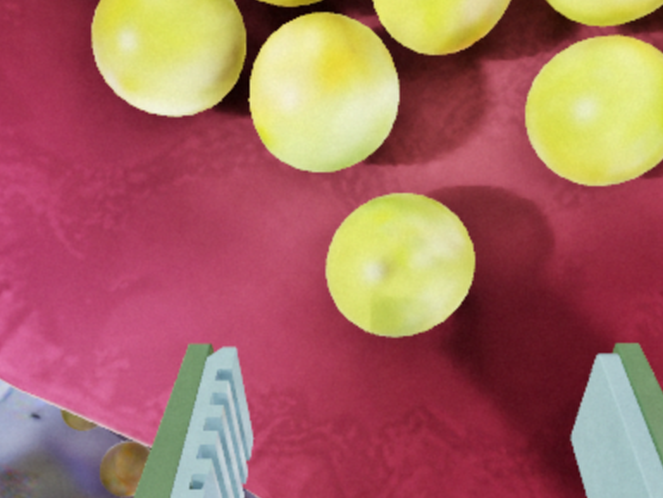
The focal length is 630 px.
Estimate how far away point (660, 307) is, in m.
0.150
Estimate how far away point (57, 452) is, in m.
0.418
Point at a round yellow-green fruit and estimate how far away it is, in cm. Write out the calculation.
Pixel: (398, 266)
Opposite edges: (333, 297), (466, 231)
Size in pixels = √((466 − 333)² + (297 − 231)²) = 148 px
True size ≈ 3.1 cm
Depth = focal length × true size / size in pixels = 630 × 3.1 / 148 = 13.2 cm
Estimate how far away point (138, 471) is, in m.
0.418
